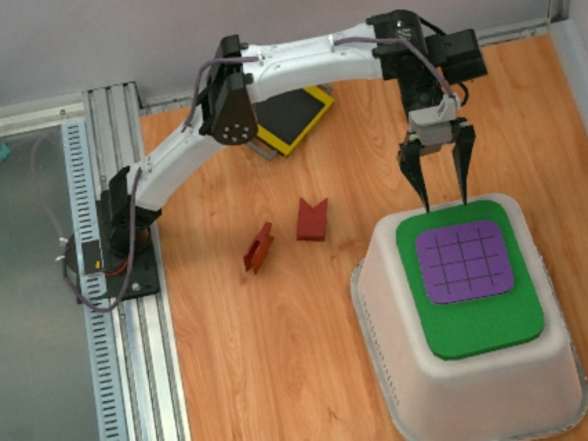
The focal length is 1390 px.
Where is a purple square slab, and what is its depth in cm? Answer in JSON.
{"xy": [464, 250], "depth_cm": 191.6}
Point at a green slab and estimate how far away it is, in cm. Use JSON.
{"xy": [442, 326], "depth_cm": 186.1}
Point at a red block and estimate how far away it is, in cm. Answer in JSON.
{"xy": [308, 231], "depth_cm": 214.8}
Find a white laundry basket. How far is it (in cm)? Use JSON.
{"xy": [482, 389], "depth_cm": 186.8}
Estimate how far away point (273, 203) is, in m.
2.200
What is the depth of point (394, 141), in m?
2.244
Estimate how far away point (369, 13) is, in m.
2.312
